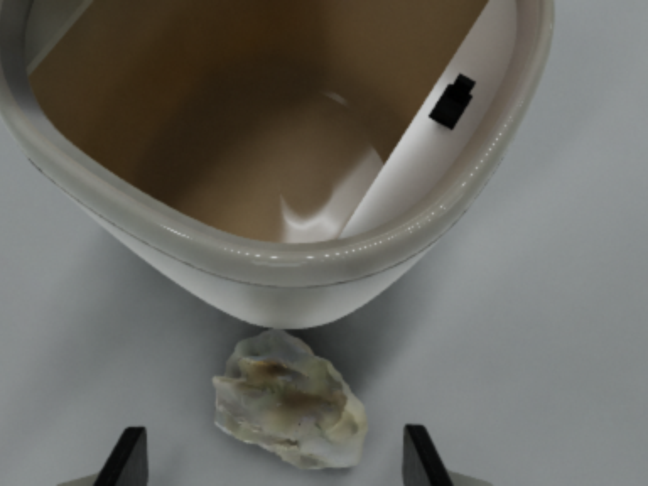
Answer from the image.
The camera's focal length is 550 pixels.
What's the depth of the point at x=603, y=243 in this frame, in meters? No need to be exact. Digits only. 0.27
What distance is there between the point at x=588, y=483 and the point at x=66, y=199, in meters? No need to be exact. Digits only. 0.27
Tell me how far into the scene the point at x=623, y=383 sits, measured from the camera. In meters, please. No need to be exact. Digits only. 0.25
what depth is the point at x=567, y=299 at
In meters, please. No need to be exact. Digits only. 0.26
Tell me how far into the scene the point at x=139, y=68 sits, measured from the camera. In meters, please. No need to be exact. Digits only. 0.22
